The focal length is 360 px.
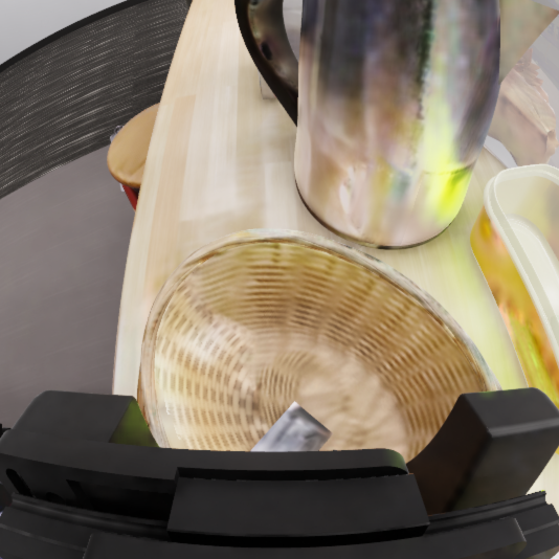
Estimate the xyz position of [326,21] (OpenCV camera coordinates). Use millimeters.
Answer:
(25, -134, 150)

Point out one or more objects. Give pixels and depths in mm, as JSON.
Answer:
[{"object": "silver metal jug", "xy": [381, 44], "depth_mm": 141}]

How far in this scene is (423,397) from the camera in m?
0.182

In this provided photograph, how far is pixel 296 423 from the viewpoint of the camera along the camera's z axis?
190 mm

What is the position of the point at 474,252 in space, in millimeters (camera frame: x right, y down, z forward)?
(162, -26, 266)

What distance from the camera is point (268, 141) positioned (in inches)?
13.46

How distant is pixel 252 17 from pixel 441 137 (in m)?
0.171

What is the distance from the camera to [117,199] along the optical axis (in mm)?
1600

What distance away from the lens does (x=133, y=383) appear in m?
0.248

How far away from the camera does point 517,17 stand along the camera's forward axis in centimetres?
11.3

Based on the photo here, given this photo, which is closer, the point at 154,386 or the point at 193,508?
the point at 193,508

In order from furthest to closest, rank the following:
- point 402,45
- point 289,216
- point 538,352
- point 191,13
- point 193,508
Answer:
1. point 191,13
2. point 289,216
3. point 538,352
4. point 402,45
5. point 193,508

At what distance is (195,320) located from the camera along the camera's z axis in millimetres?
203

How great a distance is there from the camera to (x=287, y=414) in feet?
0.638

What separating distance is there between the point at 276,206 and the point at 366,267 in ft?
0.483

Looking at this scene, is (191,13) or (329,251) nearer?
(329,251)

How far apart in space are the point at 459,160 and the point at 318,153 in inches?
3.65

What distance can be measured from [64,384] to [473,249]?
4.852ft
